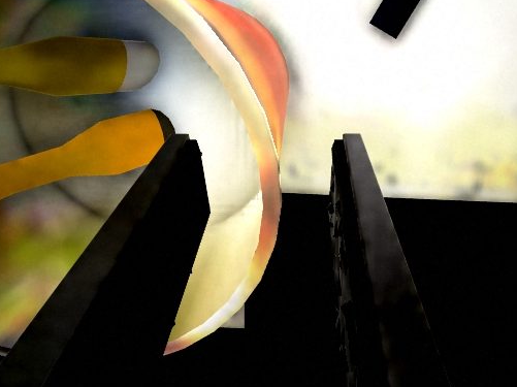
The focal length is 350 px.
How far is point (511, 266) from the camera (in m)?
0.26
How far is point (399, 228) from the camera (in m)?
0.24
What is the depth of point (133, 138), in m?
0.12
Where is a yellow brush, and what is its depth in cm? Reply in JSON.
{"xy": [22, 68], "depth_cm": 9.4}
